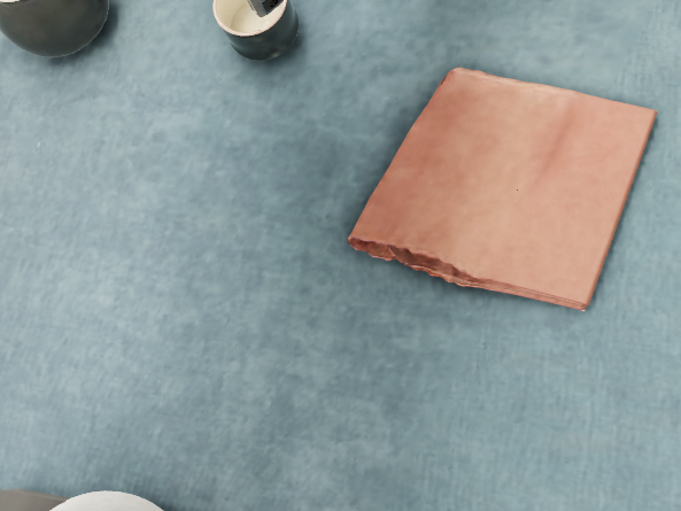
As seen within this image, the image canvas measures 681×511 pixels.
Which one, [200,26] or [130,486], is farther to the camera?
[200,26]

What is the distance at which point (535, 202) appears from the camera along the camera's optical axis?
0.536m

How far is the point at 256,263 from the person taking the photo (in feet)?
1.878

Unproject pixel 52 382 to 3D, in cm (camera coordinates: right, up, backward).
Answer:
(-20.9, -9.3, -57.7)

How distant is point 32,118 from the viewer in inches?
25.21

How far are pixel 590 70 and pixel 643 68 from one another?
3.7 cm

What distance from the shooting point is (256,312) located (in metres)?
0.563

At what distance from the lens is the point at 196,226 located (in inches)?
23.18

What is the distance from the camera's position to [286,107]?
60.1cm

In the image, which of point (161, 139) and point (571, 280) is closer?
point (571, 280)

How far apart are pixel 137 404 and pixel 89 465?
53mm

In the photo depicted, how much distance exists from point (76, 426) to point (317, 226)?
22.3 cm

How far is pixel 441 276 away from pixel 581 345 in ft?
0.337

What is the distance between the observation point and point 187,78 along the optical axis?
24.56 inches

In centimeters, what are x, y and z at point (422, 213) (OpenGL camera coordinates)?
(5.7, 3.0, -54.6)

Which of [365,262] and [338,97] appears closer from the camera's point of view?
[365,262]

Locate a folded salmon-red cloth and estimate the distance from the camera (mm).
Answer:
[567, 175], 538 mm

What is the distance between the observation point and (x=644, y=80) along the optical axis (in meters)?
0.554
